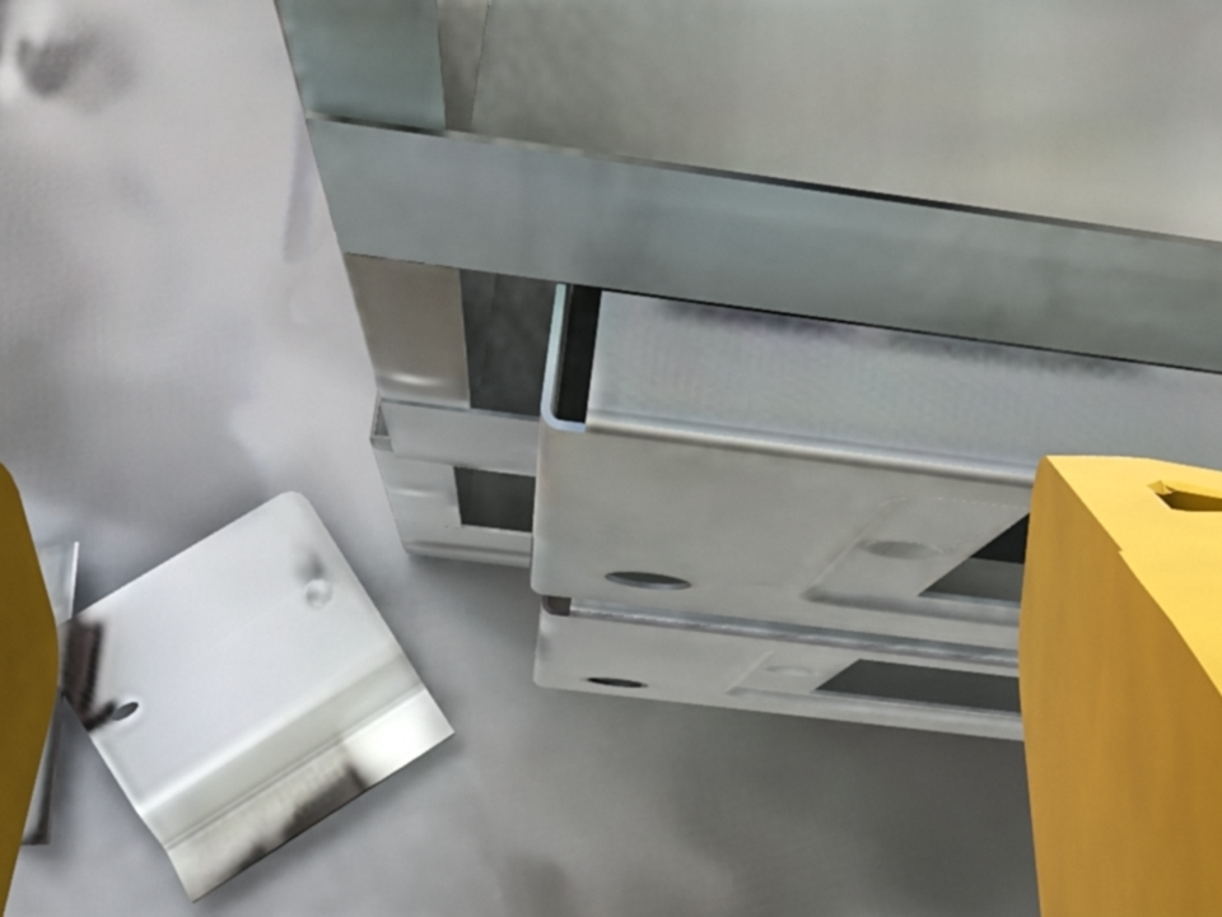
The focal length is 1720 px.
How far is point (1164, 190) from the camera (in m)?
0.20
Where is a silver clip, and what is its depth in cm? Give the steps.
Pixel: (227, 699)
Opposite edges: (112, 773), (375, 607)
Apparent size = √((375 - 112)² + (773 - 607)²) = 311 px
True size ≈ 6.0 cm
Depth = focal length · true size / apparent size = 1720 · 6.0 / 311 = 33.2 cm
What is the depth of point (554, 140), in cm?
19.4
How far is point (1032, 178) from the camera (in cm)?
20.1
